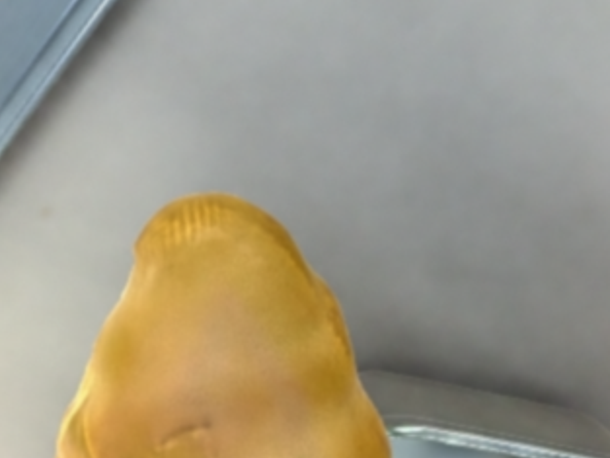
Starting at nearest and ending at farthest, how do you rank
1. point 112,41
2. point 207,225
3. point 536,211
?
point 207,225
point 112,41
point 536,211

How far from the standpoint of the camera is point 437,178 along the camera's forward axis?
0.795 ft

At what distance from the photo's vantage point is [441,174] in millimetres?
242

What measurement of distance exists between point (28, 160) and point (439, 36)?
0.13 meters

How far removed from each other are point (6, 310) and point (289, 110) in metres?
0.11

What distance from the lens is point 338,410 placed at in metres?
0.12

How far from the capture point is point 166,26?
222mm

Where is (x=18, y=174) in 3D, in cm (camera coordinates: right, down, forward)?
(-8.6, -1.6, 22.8)

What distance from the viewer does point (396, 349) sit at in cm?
25.7

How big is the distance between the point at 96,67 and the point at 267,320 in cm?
13.4

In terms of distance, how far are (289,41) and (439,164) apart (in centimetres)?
5.9

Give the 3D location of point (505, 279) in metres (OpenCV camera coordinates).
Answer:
(0.064, 0.017, 0.254)

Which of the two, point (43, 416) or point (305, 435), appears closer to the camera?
point (305, 435)

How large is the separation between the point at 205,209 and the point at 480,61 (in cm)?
14.0

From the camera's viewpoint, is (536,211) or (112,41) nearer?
(112,41)

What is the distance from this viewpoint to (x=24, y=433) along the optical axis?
0.25 meters

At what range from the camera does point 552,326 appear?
0.26m

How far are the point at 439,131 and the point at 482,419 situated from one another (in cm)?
8.7

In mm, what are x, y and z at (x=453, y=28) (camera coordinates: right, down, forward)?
(42, -57, 231)

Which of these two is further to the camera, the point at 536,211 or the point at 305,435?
the point at 536,211

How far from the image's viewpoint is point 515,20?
0.23 m

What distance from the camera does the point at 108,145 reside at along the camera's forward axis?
9.01 inches

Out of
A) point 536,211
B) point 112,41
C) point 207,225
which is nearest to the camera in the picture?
point 207,225
